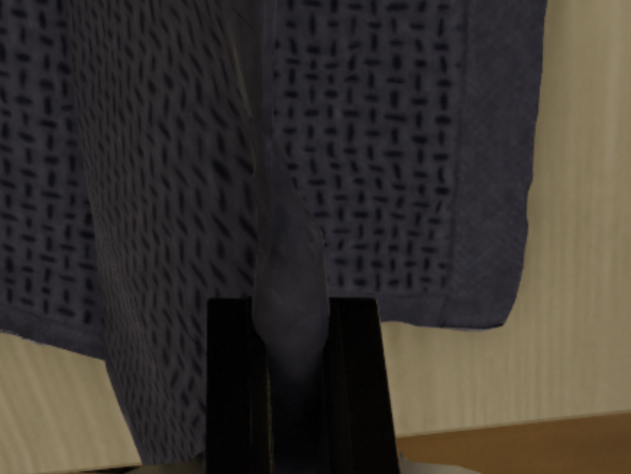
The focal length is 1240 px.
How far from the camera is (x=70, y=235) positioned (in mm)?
244

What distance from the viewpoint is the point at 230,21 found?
5.36 inches

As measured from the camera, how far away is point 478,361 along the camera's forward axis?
30.0 centimetres

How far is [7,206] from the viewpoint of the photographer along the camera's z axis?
24.2cm

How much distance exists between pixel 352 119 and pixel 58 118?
60 mm

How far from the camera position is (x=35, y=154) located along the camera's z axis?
9.15 inches

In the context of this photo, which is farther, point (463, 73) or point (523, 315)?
point (523, 315)

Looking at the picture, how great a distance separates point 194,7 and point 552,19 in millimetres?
112

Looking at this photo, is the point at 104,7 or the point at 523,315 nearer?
the point at 104,7

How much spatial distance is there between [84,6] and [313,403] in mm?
87

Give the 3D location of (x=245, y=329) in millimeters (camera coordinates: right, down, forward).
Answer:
(-8, 11, 143)

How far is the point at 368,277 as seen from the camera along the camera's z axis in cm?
27.7

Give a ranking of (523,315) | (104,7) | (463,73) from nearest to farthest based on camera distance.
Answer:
(104,7)
(463,73)
(523,315)

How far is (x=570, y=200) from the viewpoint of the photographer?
27.2cm

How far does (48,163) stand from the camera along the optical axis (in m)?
0.233

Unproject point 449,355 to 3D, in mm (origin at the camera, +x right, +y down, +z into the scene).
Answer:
(32, 28, 298)

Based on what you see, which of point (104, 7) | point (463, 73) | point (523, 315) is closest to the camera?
point (104, 7)

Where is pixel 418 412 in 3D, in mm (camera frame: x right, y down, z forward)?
(26, 44, 310)

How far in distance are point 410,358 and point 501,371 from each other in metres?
0.023

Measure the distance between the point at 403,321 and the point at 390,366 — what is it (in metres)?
0.019

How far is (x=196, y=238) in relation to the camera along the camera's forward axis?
176 millimetres

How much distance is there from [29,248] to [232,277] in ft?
0.299
